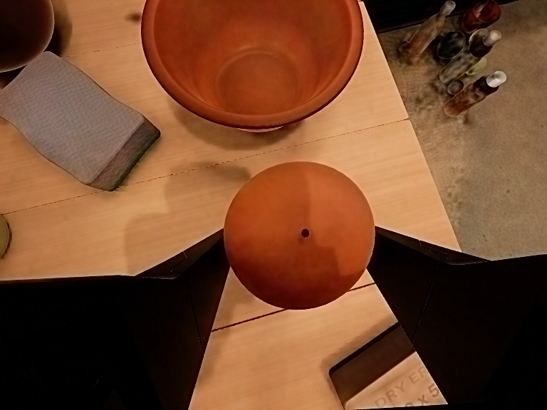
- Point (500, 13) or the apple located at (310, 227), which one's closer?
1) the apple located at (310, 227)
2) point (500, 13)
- 1) the apple located at (310, 227)
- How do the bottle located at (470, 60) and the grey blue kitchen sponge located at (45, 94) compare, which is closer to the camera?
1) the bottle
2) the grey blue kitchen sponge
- 2) the grey blue kitchen sponge
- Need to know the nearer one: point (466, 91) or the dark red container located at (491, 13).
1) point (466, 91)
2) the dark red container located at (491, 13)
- 1) point (466, 91)
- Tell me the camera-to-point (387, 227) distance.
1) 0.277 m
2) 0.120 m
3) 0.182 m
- 3) 0.182 m
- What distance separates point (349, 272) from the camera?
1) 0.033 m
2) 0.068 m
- 2) 0.068 m
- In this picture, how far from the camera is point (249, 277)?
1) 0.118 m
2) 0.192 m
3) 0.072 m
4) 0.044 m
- 3) 0.072 m
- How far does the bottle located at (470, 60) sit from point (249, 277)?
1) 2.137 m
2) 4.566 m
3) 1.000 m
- 3) 1.000 m
